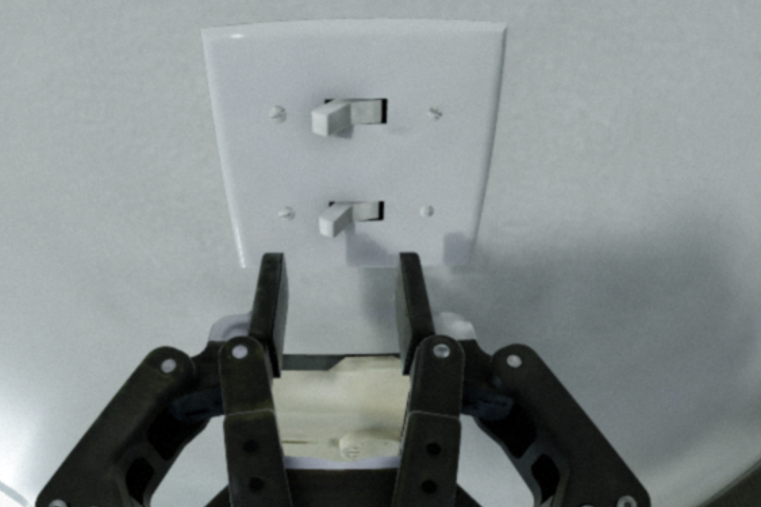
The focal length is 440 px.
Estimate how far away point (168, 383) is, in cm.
9.7
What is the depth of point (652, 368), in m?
0.28
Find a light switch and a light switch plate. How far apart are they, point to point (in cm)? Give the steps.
Light switch: pixel (369, 210), depth ≈ 18.7 cm
Light switch plate: pixel (269, 89), depth ≈ 15.8 cm
Difference across the image ≈ 6.0 cm
Depth difference = 18.7 − 15.8 = 2.9 cm
Straight-line distance = √(difference across the image² + depth difference²) = √(6.0² + 2.9²) = 6.7 cm
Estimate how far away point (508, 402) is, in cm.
10.1
